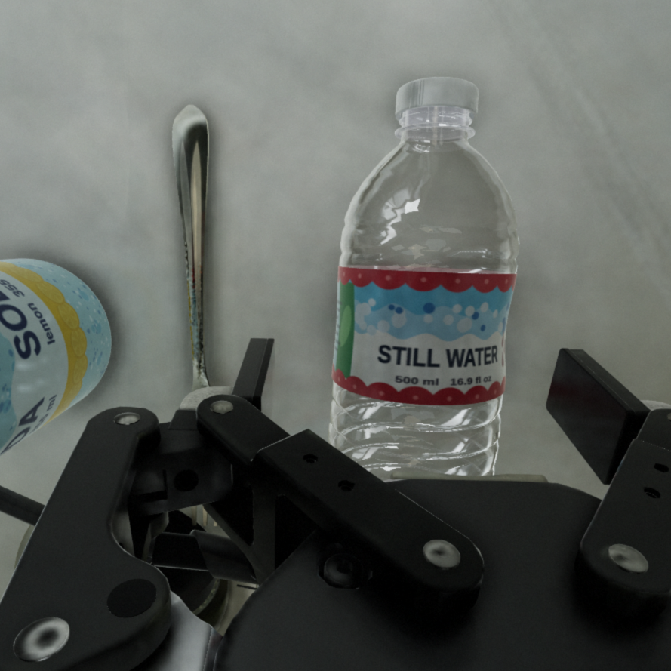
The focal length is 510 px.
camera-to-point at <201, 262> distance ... 21.1 centimeters
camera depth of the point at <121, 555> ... 7.1 centimeters
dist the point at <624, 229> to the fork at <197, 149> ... 17.8 centimeters
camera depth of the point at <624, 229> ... 21.7 centimeters
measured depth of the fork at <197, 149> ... 20.5 centimeters
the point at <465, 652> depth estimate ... 6.4 centimeters
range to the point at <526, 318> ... 22.4 centimeters
